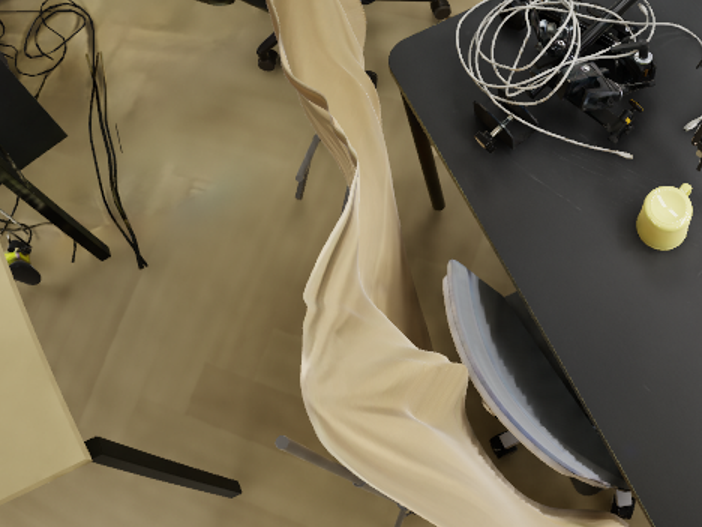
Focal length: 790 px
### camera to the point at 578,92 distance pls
Approx. 1.37 meters.

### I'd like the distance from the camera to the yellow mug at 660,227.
Approx. 1.27 meters.

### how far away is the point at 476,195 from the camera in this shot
Approx. 1.46 meters.

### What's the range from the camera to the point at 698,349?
Approx. 1.26 meters.

